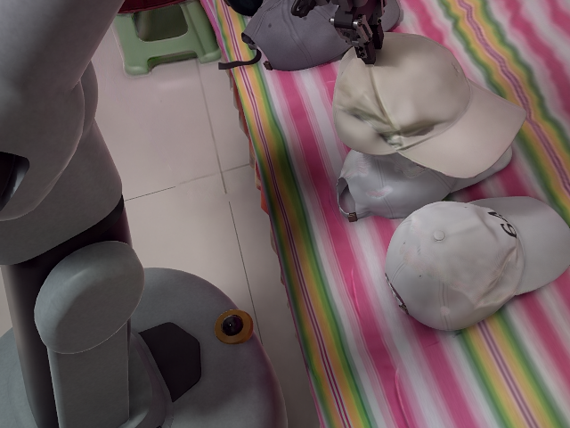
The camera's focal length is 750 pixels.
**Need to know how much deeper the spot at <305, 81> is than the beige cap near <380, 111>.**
Estimated 386 millimeters.

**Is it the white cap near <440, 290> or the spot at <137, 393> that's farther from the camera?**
The spot at <137, 393> is the farther one.

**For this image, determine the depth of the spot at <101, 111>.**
Depth: 2155 millimeters.

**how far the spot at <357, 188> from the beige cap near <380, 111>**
~195 millimeters

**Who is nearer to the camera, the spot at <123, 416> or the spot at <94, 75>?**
The closer one is the spot at <94, 75>.

